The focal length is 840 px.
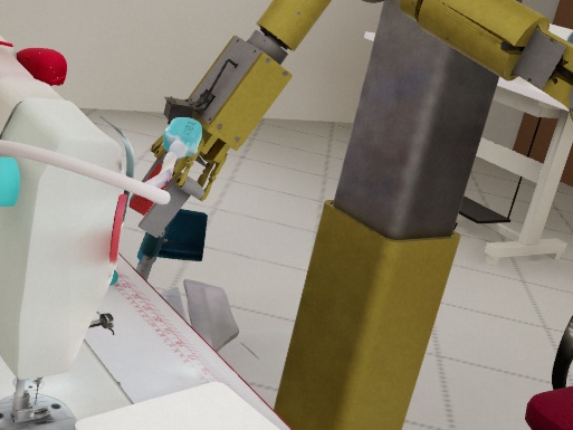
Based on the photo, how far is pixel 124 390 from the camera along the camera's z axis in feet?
2.38

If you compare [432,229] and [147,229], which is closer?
[147,229]

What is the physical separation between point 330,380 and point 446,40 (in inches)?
20.36

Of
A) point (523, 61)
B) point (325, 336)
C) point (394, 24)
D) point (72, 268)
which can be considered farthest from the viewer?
point (325, 336)

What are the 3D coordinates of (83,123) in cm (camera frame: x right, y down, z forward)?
(-14.2, -6.4, 58.0)

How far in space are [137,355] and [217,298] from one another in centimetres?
75.8

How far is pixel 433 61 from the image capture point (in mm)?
985

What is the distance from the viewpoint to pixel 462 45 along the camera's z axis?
0.79 m

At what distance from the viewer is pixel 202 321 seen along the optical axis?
4.745 feet

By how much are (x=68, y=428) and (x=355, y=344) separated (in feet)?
1.67

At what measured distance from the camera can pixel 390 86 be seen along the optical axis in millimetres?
1040

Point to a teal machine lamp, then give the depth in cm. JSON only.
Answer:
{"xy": [6, 174], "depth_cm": 55.8}

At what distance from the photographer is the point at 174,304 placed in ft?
5.08

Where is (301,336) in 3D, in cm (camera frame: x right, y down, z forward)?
(2.0, 17.1, 118.0)

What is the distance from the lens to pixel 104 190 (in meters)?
0.57

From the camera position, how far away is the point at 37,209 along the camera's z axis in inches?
21.69

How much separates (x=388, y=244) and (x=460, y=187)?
13.1cm

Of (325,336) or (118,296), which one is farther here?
(325,336)
